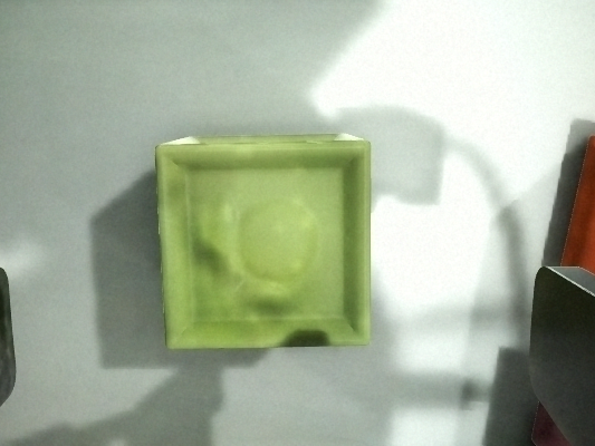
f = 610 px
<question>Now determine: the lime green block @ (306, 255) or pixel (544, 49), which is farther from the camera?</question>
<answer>pixel (544, 49)</answer>
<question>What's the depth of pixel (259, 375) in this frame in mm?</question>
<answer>~219 millimeters</answer>
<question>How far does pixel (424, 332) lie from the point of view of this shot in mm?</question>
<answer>~218 millimeters</answer>
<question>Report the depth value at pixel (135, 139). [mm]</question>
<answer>~203 millimeters</answer>
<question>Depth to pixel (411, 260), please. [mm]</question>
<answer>~213 millimeters</answer>
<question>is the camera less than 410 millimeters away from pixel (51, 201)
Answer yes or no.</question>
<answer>yes</answer>
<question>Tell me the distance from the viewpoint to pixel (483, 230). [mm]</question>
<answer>~212 millimeters</answer>
